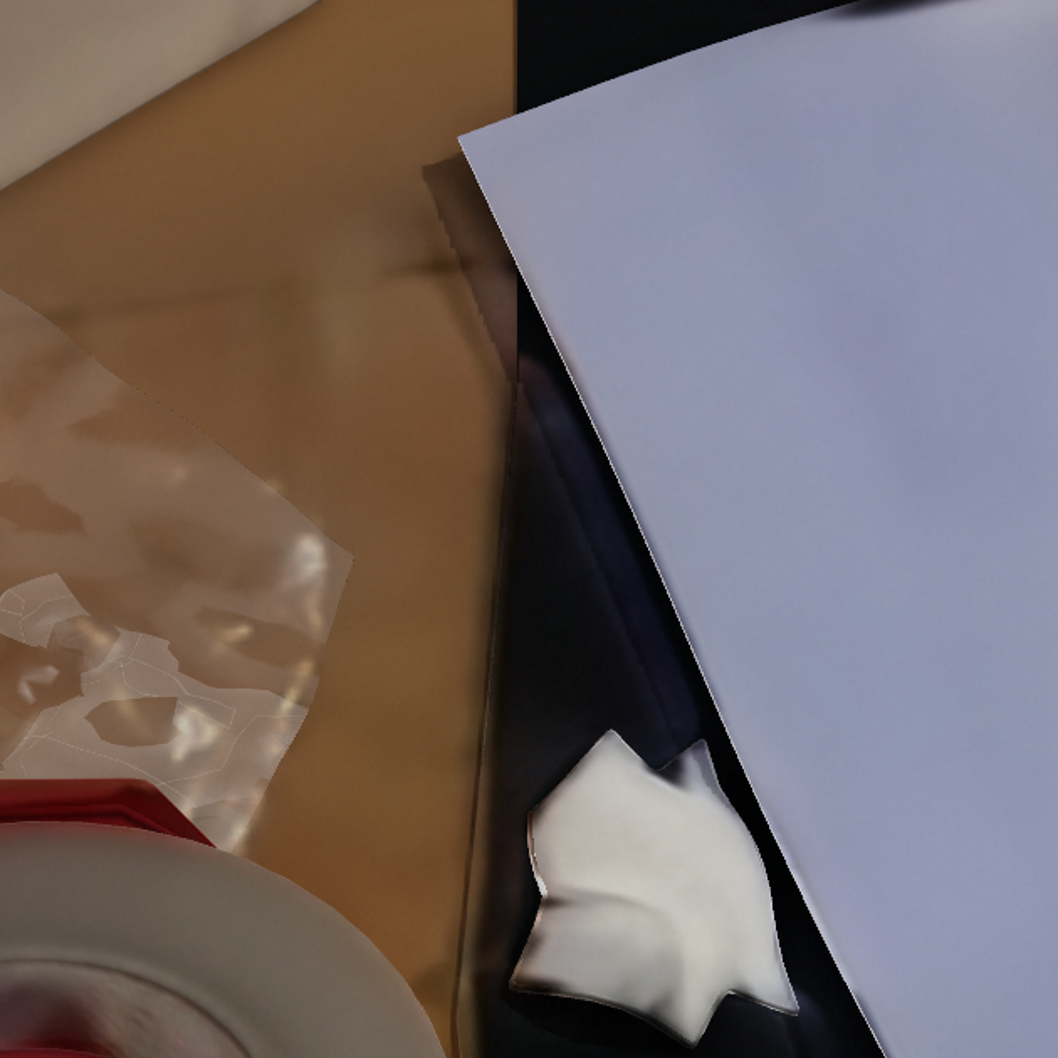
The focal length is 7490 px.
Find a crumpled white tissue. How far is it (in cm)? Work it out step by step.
Pixel: (662, 858)
Edge pixels: (534, 875), (772, 902)
Size in pixels = sqrt((772 - 534)**2 + (902 - 875)**2) = 240 px
True size ~ 3.7 cm
Depth = focal length * true size / size in pixels = 7490 * 3.7 / 240 = 115.5 cm
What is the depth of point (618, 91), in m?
1.231
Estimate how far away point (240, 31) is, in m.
1.245
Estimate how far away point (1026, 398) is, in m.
1.193
